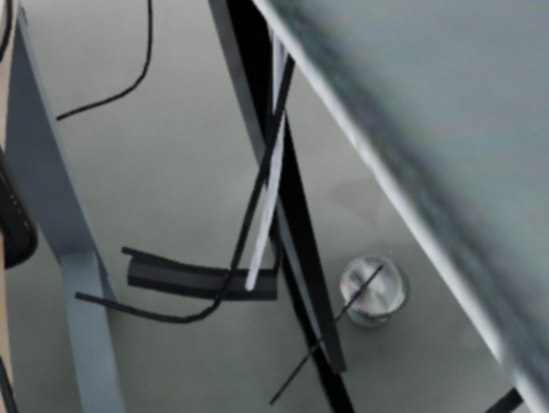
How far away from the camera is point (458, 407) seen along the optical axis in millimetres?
1030

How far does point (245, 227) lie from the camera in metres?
0.333

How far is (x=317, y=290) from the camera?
71.3 cm

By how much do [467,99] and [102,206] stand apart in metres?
1.210

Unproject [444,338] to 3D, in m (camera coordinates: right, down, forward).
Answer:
(0.347, 0.276, 1.119)

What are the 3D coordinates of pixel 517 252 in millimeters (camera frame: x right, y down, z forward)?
(62, 12, 135)

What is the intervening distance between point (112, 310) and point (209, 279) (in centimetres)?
82.0

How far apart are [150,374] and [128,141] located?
0.605 m

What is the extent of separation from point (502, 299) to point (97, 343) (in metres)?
0.811

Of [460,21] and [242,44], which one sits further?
[242,44]

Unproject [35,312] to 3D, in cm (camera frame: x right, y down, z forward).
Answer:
(-50.9, 21.9, 112.3)

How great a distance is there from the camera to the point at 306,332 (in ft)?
3.372

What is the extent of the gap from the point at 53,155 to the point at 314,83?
25.47 inches

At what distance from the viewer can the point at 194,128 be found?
4.714ft

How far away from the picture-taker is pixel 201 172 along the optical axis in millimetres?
1354

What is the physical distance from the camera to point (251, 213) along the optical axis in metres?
0.327

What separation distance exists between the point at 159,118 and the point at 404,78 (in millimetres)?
1341

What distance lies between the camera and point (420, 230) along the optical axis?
0.151 m

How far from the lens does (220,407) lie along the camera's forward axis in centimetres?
102.6
